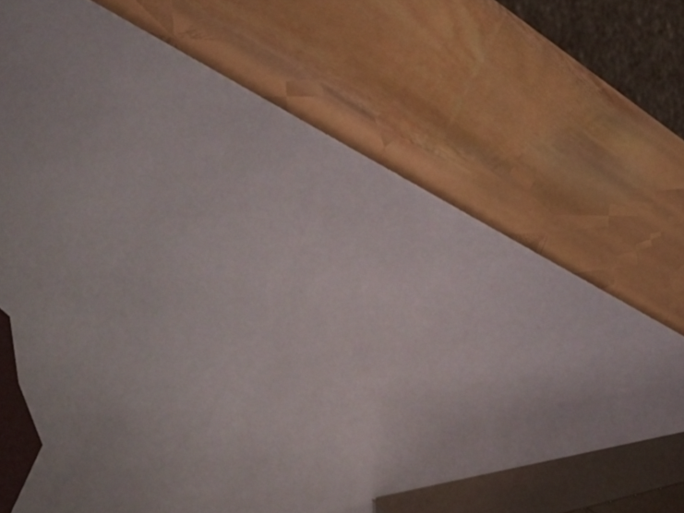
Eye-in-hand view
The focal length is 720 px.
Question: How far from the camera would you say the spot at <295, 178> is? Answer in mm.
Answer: 272

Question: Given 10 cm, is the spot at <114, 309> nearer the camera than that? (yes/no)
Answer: no

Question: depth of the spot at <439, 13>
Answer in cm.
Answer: 31.0

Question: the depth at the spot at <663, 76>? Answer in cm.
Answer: 110.6

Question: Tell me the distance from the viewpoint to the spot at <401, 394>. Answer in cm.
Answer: 29.8

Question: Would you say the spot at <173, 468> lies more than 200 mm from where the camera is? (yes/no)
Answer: yes

